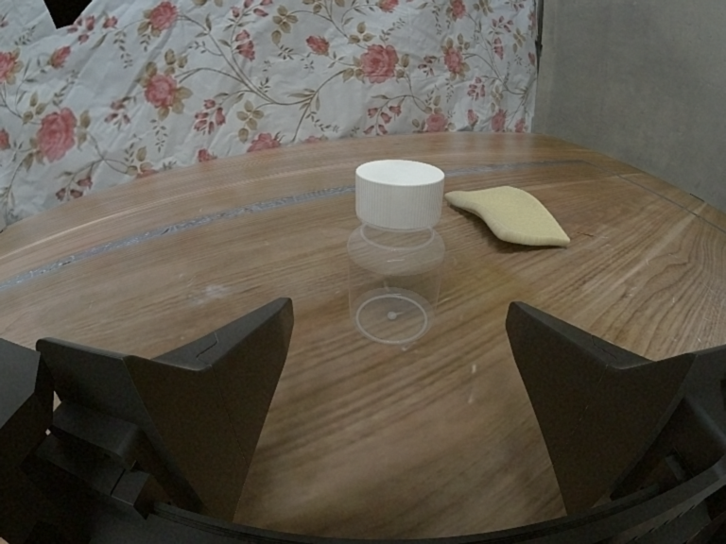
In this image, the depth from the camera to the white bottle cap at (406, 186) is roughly 11.7 cm.
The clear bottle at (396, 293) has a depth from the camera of 13.9 cm.
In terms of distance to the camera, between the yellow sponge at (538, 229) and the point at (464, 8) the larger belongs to the point at (464, 8).
